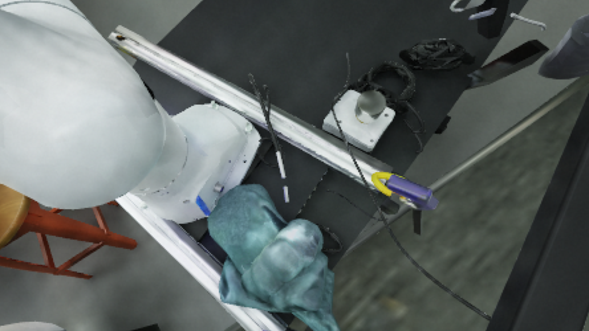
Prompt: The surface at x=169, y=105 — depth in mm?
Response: Approximately 598mm.

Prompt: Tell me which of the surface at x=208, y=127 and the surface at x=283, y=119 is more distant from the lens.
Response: That's the surface at x=283, y=119.

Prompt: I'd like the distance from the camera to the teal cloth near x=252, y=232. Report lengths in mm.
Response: Somewhere near 464mm.

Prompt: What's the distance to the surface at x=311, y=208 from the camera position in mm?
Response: Estimated at 544mm.

